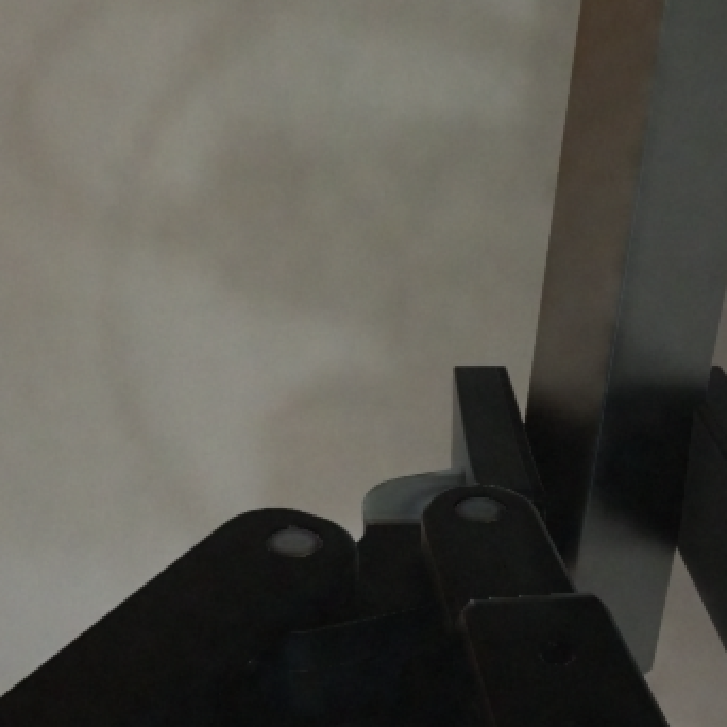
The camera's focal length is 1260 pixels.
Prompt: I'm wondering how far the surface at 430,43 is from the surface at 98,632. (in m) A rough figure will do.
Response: 0.17 m

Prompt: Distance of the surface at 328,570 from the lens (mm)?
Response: 117 mm

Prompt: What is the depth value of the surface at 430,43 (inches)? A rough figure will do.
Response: 10 in

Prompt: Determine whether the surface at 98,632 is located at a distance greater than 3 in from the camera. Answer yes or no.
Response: yes

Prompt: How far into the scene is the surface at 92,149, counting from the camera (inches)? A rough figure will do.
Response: 15 in

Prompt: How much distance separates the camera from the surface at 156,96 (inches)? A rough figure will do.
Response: 13 in

